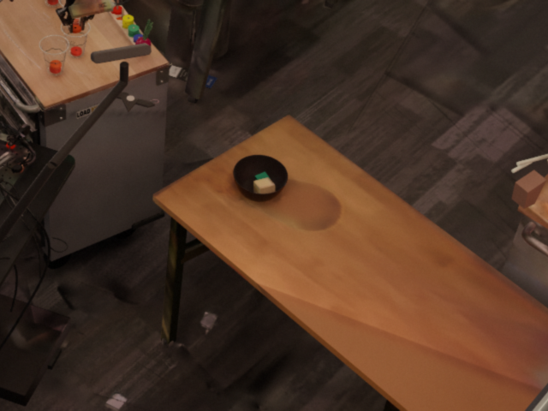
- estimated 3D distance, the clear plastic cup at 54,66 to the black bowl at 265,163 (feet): 2.4
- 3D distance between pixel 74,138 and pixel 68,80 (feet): 1.9
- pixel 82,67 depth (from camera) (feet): 13.4
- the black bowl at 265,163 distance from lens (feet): 13.2
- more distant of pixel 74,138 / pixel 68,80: pixel 68,80
